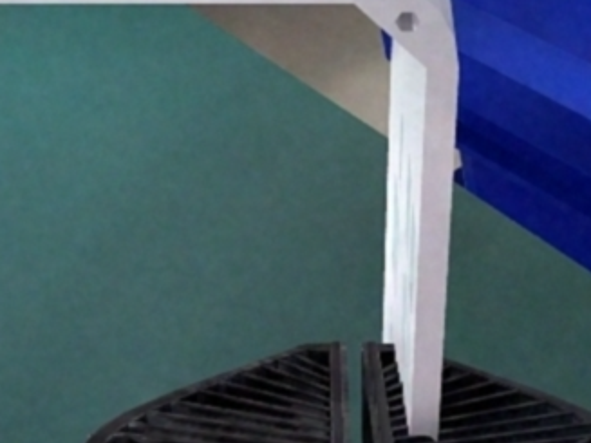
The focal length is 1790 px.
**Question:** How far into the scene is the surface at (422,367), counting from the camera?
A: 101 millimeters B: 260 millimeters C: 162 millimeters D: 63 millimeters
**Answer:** C

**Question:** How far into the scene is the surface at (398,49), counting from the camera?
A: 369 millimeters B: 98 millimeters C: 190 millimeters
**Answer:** C

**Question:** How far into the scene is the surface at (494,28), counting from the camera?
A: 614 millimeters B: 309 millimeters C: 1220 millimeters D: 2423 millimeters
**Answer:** A

